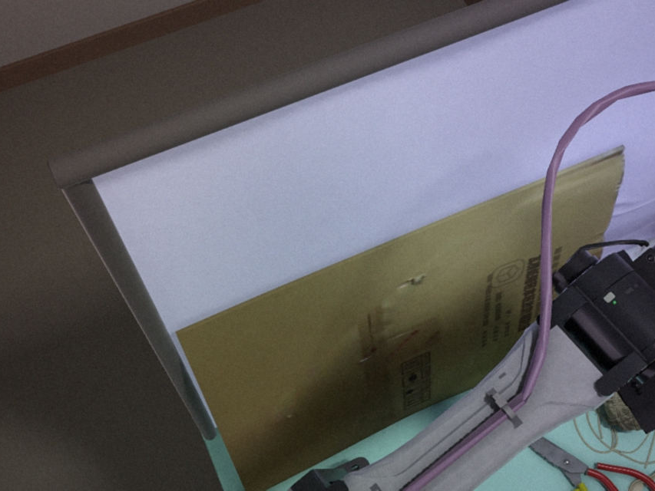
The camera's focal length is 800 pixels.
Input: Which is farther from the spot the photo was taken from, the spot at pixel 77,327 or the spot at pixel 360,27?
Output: the spot at pixel 360,27
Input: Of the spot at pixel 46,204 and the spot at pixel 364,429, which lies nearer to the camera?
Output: the spot at pixel 364,429
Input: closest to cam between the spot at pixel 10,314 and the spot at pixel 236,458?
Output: the spot at pixel 236,458
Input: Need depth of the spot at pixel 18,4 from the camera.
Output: about 1.96 meters
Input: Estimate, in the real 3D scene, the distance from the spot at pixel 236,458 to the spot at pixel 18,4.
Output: about 1.50 meters
